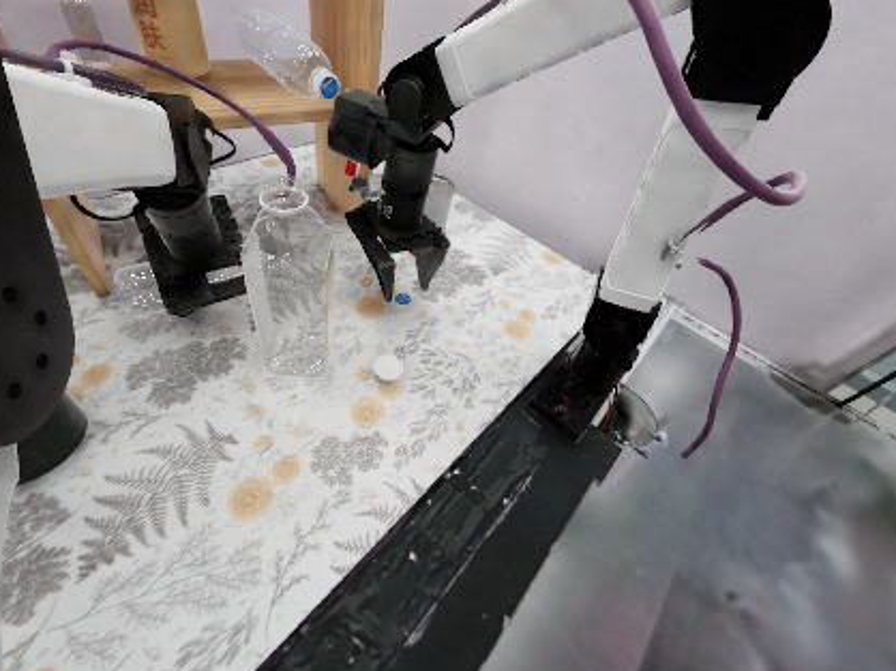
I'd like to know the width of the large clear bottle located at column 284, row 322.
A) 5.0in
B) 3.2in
B
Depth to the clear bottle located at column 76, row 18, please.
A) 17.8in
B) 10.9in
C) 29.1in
A
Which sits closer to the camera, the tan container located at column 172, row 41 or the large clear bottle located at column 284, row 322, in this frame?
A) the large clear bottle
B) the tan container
A
